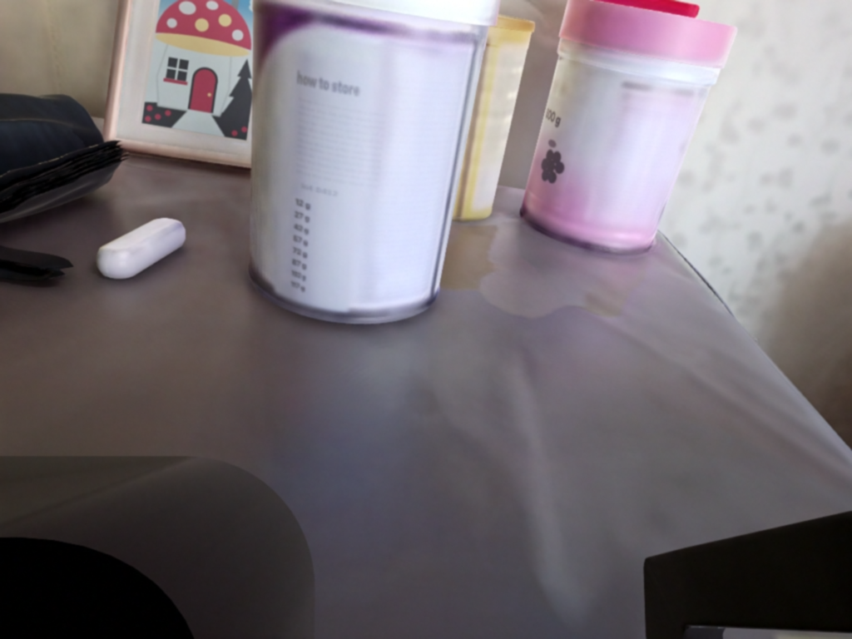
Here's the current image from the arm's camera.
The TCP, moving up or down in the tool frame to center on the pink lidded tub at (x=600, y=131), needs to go 23.1 centimetres up.
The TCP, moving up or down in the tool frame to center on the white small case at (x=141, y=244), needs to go 11.5 centimetres up.
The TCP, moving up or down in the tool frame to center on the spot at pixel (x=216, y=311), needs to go 7.3 centimetres up.
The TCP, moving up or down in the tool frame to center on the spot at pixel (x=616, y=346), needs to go 5.5 centimetres up.
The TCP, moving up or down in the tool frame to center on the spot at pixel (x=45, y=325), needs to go 6.2 centimetres up.
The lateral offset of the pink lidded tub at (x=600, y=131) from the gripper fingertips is 14.8 centimetres right.
